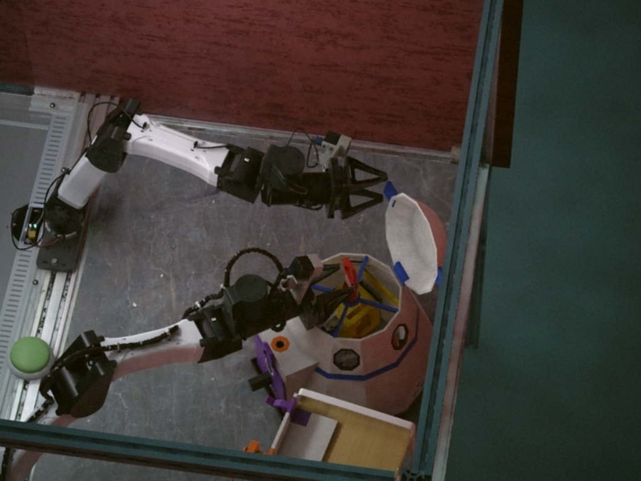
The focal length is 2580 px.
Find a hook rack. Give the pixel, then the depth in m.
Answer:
[293, 436], 4.284 m

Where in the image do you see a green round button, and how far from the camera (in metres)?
[36,354], 4.725 metres

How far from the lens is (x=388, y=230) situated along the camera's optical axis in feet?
14.978

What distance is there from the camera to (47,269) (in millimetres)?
4855

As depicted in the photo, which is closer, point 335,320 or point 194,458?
point 194,458

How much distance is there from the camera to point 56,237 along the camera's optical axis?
488.2cm

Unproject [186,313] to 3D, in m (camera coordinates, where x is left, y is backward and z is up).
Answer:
(0.231, -4.454, -0.126)

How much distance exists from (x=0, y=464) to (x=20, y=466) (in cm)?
3.5

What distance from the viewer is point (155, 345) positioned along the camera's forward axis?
4358mm

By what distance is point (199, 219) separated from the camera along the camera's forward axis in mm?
4917

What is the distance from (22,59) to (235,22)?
1.571 feet

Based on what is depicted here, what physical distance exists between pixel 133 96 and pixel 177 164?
580 mm

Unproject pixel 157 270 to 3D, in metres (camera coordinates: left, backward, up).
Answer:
(0.307, -4.859, -0.056)

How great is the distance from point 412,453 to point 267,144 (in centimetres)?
89.6

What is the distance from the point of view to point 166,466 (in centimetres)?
360.7

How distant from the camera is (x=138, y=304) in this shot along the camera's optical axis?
4820 millimetres

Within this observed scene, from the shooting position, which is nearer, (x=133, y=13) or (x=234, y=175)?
(x=234, y=175)

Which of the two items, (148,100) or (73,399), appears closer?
(73,399)

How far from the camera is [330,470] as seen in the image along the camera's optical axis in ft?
11.750
